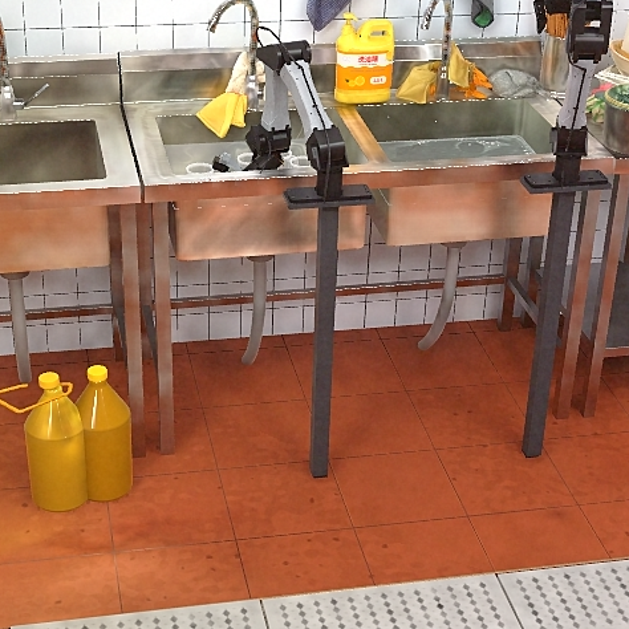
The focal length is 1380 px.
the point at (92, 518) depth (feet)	11
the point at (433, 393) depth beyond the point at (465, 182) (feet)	2
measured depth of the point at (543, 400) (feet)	12
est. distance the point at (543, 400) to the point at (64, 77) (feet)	5
